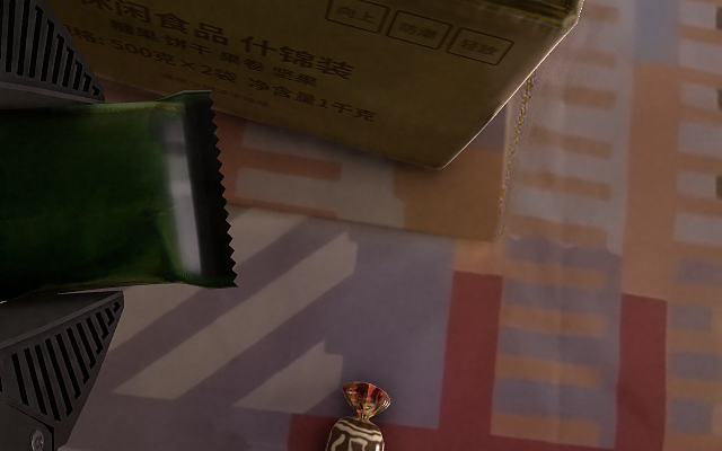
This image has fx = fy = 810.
<question>The dark green snack packet at x=121, y=179 closer than 11 cm to the lens? Write 1 for yes and 0 for no.</question>
<answer>0</answer>
<question>point x=626, y=146 further from lens than point x=82, y=369
Write 1 for yes and 0 for no.</question>
<answer>1</answer>
<question>From where this photo was taken, how far away is point x=37, y=58?</question>
<answer>About 16.6 cm.</answer>
<question>Which has more distance from the camera: point x=100, y=357 or point x=271, y=373?</question>
<answer>Point x=271, y=373.</answer>
<question>dist point x=626, y=146 to the dark green snack packet at x=121, y=179?</question>
<answer>About 30.4 cm.</answer>
<question>For this image, is point x=565, y=158 less than 64 cm away from the camera? Write 1 for yes and 0 for no.</question>
<answer>1</answer>
